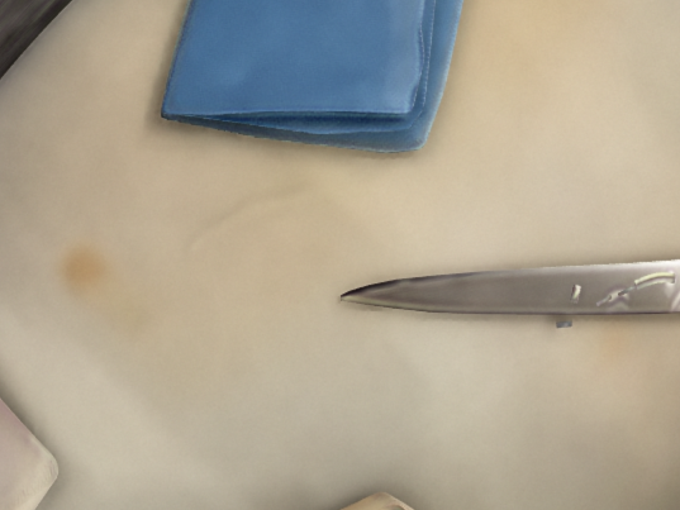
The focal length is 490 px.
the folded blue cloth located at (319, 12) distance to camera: 18.8 cm
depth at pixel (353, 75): 18.5 cm
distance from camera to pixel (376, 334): 19.3 cm
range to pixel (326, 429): 19.0 cm
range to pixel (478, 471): 18.9 cm
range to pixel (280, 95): 18.4 cm
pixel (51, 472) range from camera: 17.9 cm
